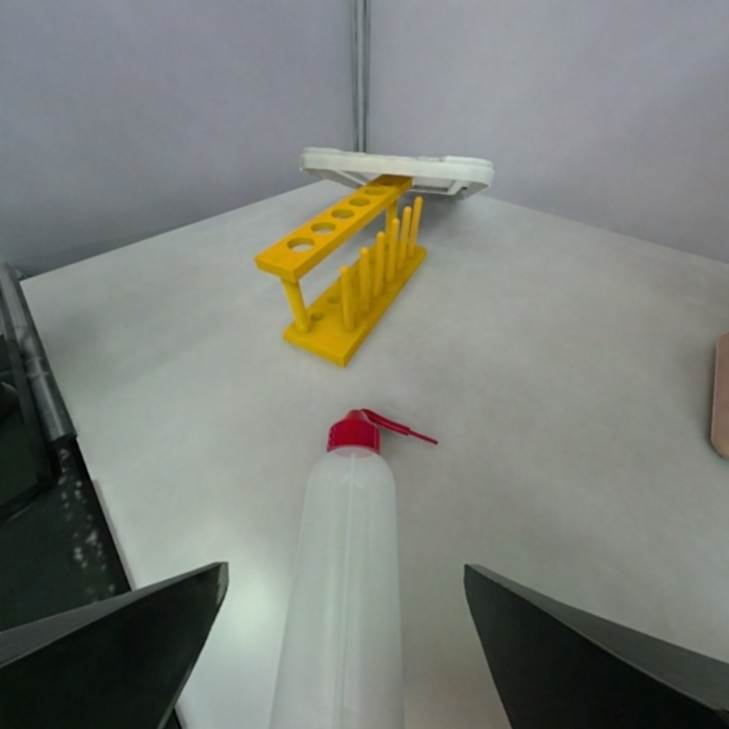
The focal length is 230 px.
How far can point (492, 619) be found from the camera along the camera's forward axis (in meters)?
0.065

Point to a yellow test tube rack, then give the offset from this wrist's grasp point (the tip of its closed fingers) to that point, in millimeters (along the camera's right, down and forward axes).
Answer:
(358, 309), offset (0, -129, 177)

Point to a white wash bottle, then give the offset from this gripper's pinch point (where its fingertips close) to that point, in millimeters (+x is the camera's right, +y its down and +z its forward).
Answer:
(357, 679), offset (4, 46, 3)

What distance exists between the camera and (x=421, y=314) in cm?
27.4

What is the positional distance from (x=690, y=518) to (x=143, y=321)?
0.512 metres

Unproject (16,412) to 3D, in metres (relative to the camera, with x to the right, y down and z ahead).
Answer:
(-0.277, 0.038, 0.184)

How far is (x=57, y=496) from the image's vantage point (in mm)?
160

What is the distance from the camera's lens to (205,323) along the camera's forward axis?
0.870ft

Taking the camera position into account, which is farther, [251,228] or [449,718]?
[251,228]

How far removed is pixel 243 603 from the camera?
13.3 centimetres

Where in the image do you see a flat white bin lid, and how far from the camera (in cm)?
[467,177], 22.7 cm

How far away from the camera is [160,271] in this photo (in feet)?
1.068

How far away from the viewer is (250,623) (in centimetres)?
12.8

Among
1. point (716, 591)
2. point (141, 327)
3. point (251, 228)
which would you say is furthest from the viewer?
point (251, 228)

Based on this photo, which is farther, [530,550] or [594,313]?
[594,313]

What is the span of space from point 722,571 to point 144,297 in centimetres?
55.9

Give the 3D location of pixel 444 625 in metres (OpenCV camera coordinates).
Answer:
(0.044, 0.144, 0.128)

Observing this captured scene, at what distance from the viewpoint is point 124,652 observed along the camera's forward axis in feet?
0.156

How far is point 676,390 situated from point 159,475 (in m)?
0.447

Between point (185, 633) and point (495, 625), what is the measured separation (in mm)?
85
